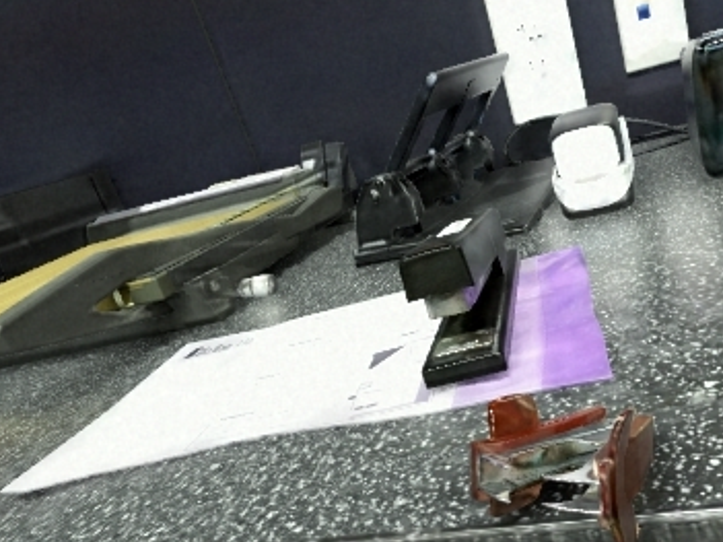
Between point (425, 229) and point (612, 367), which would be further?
point (425, 229)

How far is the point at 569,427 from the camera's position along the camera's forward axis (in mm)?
192

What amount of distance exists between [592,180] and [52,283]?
368 mm

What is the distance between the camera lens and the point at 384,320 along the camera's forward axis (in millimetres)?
404

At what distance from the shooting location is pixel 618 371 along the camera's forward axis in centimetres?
24.9

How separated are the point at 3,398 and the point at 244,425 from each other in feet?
0.937

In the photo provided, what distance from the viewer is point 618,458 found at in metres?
0.158

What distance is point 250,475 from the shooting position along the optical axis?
0.930 ft

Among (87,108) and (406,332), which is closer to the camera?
(406,332)

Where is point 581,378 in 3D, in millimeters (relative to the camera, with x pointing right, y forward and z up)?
(88, 252, -43)

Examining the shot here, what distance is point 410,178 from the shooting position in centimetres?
58.8

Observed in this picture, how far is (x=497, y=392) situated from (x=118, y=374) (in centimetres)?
31.6

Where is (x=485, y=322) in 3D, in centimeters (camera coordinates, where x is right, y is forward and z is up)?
(6.0, 31.0, -2.5)

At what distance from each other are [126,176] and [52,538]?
75.2 centimetres

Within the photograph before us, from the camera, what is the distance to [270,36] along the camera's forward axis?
835 millimetres

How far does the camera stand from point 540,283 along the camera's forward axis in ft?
1.222

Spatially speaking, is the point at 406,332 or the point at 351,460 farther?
the point at 406,332
